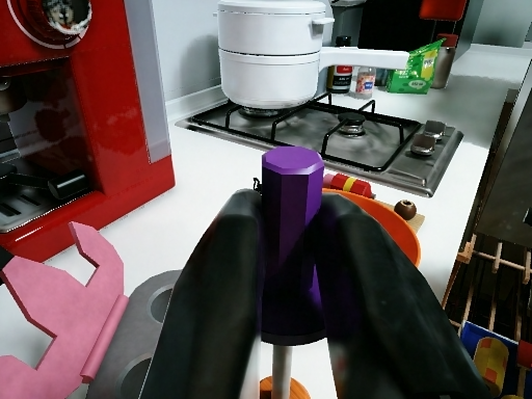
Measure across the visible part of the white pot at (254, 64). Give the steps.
Real span ≈ 34.6 cm
Opposite edges: (220, 58), (406, 62)
Apparent span = √((406 - 220)² + (62 - 58)²) = 186 px
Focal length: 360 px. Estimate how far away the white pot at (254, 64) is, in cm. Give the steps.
Distance from the camera = focal length · real span / apparent span = 360 · 34.6 / 186 = 67.0 cm
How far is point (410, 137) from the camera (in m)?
0.650
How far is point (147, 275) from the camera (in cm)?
35.5
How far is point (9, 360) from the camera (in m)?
0.152
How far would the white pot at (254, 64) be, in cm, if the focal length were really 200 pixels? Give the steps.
Distance from the camera = focal length · real span / apparent span = 200 · 34.6 / 186 = 37.2 cm
